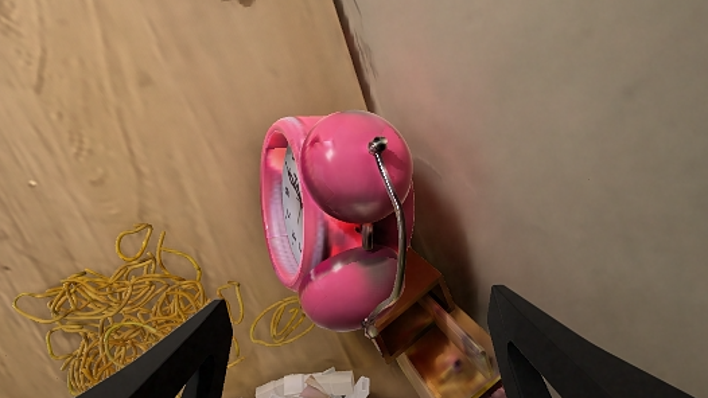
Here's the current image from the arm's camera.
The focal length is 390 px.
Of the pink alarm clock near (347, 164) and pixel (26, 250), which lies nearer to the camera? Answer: It's the pink alarm clock near (347, 164).
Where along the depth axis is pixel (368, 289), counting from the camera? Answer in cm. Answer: Roughly 15.7 cm from the viewpoint.
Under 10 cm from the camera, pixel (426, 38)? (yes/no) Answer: no
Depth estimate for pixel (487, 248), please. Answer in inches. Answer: Close to 7.8 in.
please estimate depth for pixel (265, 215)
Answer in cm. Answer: It's roughly 23.4 cm from the lens.
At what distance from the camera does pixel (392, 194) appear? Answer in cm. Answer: The depth is 13.9 cm.
